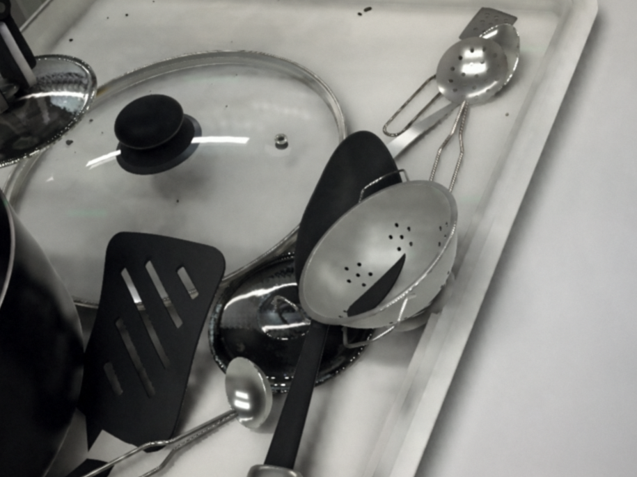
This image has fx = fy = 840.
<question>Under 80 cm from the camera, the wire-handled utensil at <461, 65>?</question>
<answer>yes</answer>
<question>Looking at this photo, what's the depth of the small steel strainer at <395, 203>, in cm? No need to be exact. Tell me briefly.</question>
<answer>The small steel strainer at <395, 203> sits about 47 cm away.</answer>
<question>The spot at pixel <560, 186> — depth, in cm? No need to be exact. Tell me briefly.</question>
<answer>51 cm or so.</answer>
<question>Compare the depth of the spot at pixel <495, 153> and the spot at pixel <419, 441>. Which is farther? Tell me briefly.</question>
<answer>The spot at pixel <495, 153> is the more distant one.</answer>
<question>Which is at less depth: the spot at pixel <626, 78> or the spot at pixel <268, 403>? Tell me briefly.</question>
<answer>The spot at pixel <268, 403>, I think.</answer>
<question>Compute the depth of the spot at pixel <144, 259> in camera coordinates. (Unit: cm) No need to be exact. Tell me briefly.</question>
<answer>I'd estimate 47 cm.</answer>
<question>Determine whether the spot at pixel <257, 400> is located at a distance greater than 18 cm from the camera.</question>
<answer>yes</answer>
